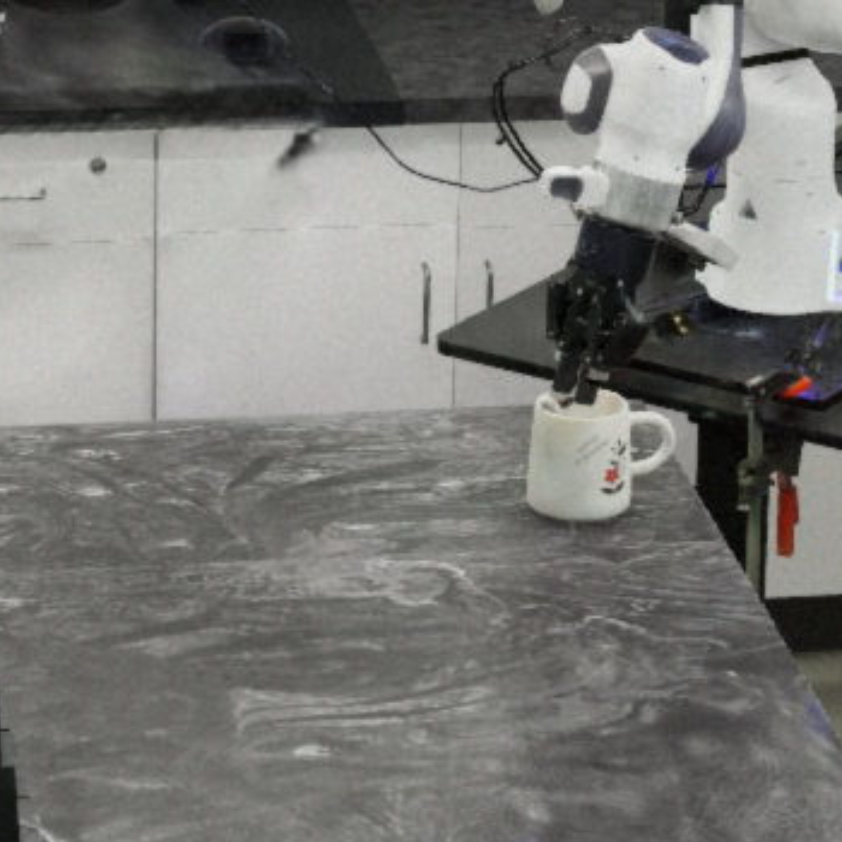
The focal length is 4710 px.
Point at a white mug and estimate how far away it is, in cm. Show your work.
Position in the image: (595, 451)
Opposite edges: (529, 450), (663, 462)
Span in the image = √((663 − 529)² + (462 − 450)²) = 135 px
Actual span ≈ 13.3 cm
Depth = focal length × actual span / span in the image = 4710 × 13.3 / 135 = 464.0 cm
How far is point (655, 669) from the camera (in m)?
4.185
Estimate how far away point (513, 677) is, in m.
4.160
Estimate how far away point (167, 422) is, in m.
4.702
